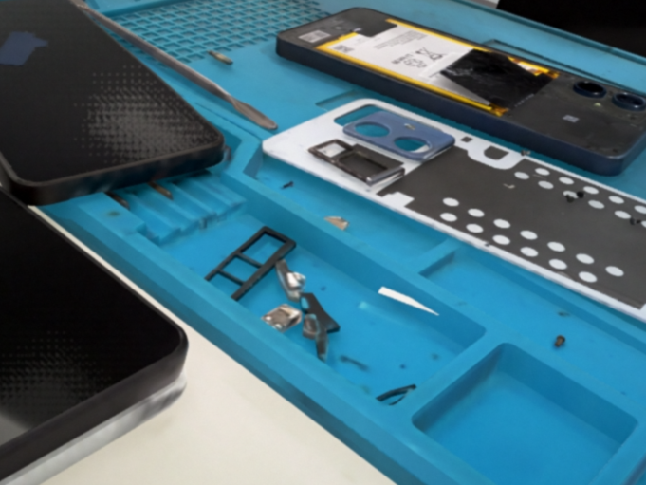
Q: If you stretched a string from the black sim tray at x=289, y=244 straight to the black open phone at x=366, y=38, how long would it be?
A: 16.9 centimetres
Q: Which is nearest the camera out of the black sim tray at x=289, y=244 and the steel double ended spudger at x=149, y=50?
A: the black sim tray
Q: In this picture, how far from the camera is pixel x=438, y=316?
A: 21.2 centimetres
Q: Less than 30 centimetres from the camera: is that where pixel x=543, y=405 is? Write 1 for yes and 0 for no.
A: 1
